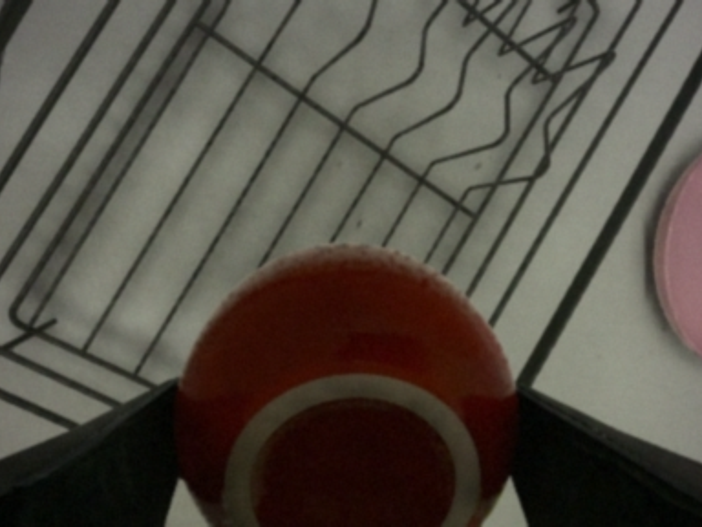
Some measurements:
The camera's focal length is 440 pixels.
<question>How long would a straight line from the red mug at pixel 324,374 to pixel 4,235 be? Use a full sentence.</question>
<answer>The distance from the red mug at pixel 324,374 to pixel 4,235 is 0.263 meters.</answer>
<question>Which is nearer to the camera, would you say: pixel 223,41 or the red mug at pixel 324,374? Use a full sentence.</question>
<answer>Of pixel 223,41 and the red mug at pixel 324,374, the shallower in depth is the red mug at pixel 324,374.</answer>
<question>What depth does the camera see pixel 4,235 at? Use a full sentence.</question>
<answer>The distance between the camera and pixel 4,235 comes out to 0.253 meters.</answer>
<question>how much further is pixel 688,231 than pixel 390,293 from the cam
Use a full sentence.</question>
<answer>The front-to-back separation from pixel 390,293 back to pixel 688,231 is 0.281 meters.</answer>
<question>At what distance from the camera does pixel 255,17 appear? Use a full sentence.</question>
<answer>The scene depth at pixel 255,17 is 0.278 meters.</answer>
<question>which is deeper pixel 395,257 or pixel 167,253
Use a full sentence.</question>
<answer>When pixel 395,257 and pixel 167,253 are compared by camera distance, the farther is pixel 167,253.</answer>
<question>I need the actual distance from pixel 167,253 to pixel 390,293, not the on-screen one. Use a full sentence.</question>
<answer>Measured point to point, pixel 167,253 and pixel 390,293 are 0.224 meters apart.</answer>
